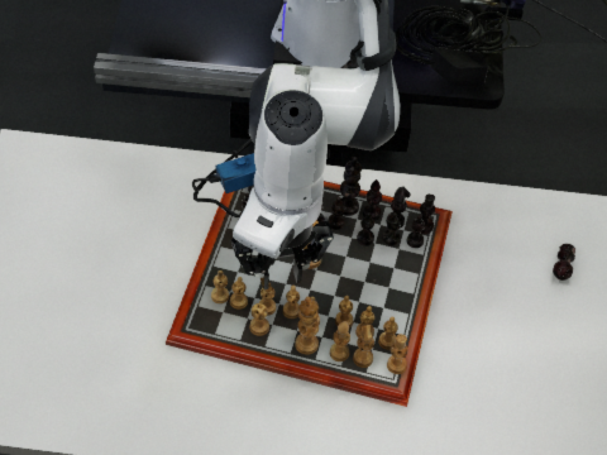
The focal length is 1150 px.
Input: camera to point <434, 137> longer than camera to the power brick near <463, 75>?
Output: Yes.
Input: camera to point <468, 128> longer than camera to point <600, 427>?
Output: Yes.
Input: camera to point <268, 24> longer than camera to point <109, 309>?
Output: Yes.
